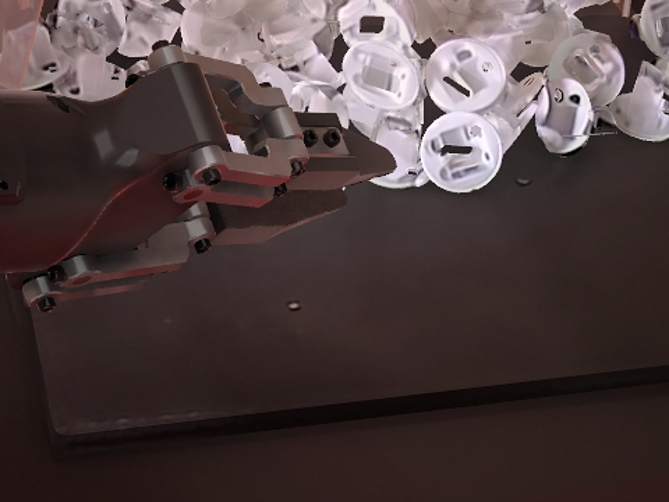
Q1. Measure the straight-line distance from the spot at (x=147, y=165) to the white cap at (x=372, y=74). I need it in cm. Reply in plain English.
A1. About 30.5 centimetres.

Q2. Measure the straight-line distance from the spot at (x=296, y=325) to the spot at (x=237, y=92). I need it in cm. Reply in plain English.
A2. About 19.8 centimetres.

Q3. Measure the straight-line distance from the spot at (x=499, y=307) to the spot at (x=131, y=214). I need it in cm. Reply in plain English.
A3. About 24.8 centimetres.

Q4. Measure the straight-line distance from the spot at (x=337, y=253) to the spot at (x=409, y=240). I need it in cm. Reply in plain English.
A4. About 3.1 centimetres.

Q5. Find the depth of the spot at (x=131, y=214). I need it in cm. Reply in plain English.
A5. About 58.5 centimetres from the camera.

Q6. How far from the camera would you say the spot at (x=337, y=253) is? I need it in cm. Reply in plain English.
A6. I'd estimate 81.2 centimetres.

Q7. Hey, which is nearer the camera, the spot at (x=147, y=165) or the white cap at (x=372, y=74)? Reply in plain English.
A7. The nearer one is the spot at (x=147, y=165).

